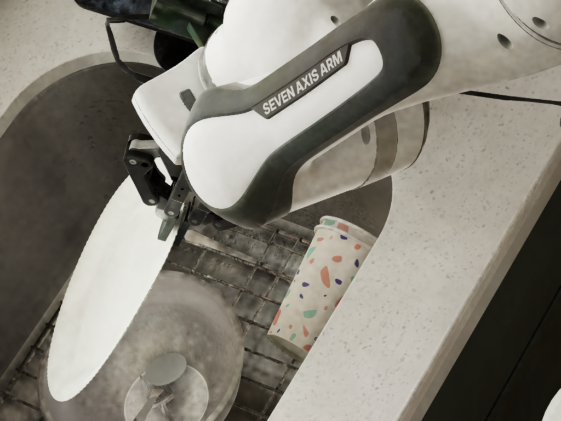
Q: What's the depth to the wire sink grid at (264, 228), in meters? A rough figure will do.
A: 2.0 m.
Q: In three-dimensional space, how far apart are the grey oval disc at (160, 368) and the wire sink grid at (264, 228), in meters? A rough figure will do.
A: approx 0.2 m
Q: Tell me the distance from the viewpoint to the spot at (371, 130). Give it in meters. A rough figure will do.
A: Roughly 1.4 m.
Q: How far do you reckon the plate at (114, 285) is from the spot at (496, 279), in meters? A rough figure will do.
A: ~0.3 m
